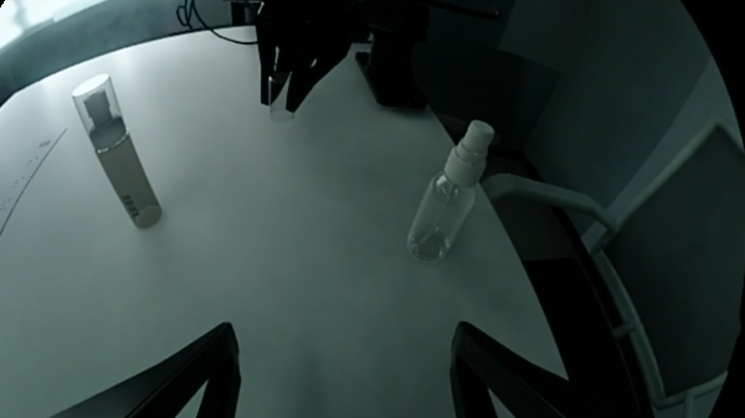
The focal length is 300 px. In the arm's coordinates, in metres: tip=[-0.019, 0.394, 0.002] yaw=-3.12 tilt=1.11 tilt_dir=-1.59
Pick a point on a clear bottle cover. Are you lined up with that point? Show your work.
Clear bottle cover: pixel (275, 102)
Spot straight below the gripper: (332, 382)
Gap right in the picture: about -0.059 m
Gap up in the picture: about 0.209 m
Picture right, in the arm's axes = (cos(yaw), sin(yaw)) = (cos(-3.12), sin(-3.12)) = (-1.000, -0.022)
Picture up, in the arm's axes = (-sin(yaw), cos(yaw)) = (0.022, -1.000)
Move = gap right * picture right + gap up * picture up = -0.059 * (-1.000, -0.022) + 0.209 * (0.022, -1.000) = (0.064, -0.208) m
Target = tip + move = (-0.019, 0.394) + (0.064, -0.208) = (0.045, 0.186) m
Length of the move = sqrt(0.064^2 + (-0.208)^2) = 0.218 m
Lined up (within 0.02 m)? 0.218 >= 0.02, so no
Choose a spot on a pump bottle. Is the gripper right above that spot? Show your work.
Pump bottle: pixel (144, 206)
Spot straight below the gripper: (332, 382)
Gap right in the picture: about -0.153 m
Gap up in the picture: about 0.110 m
Picture right, in the arm's axes = (cos(yaw), sin(yaw)) = (cos(-3.12), sin(-3.12)) = (-1.000, -0.022)
Picture up, in the arm's axes = (-sin(yaw), cos(yaw)) = (0.022, -1.000)
Move = gap right * picture right + gap up * picture up = -0.153 * (-1.000, -0.022) + 0.110 * (0.022, -1.000) = (0.155, -0.107) m
Target = tip + move = (-0.019, 0.394) + (0.155, -0.107) = (0.136, 0.287) m
Length of the move = sqrt(0.155^2 + (-0.107)^2) = 0.188 m
Lined up (within 0.02 m)? 0.188 >= 0.02, so no
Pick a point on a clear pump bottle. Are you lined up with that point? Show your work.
Clear pump bottle: pixel (443, 201)
Spot straight below the gripper: (332, 382)
Gap right in the picture: about 0.061 m
Gap up in the picture: about 0.090 m
Picture right, in the arm's axes = (cos(yaw), sin(yaw)) = (cos(-3.12), sin(-3.12)) = (-1.000, -0.022)
Picture up, in the arm's axes = (-sin(yaw), cos(yaw)) = (0.022, -1.000)
Move = gap right * picture right + gap up * picture up = 0.061 * (-1.000, -0.022) + 0.090 * (0.022, -1.000) = (-0.059, -0.091) m
Target = tip + move = (-0.019, 0.394) + (-0.059, -0.091) = (-0.078, 0.303) m
Length of the move = sqrt((-0.059)^2 + (-0.091)^2) = 0.108 m
Lined up (within 0.02 m)? 0.108 >= 0.02, so no
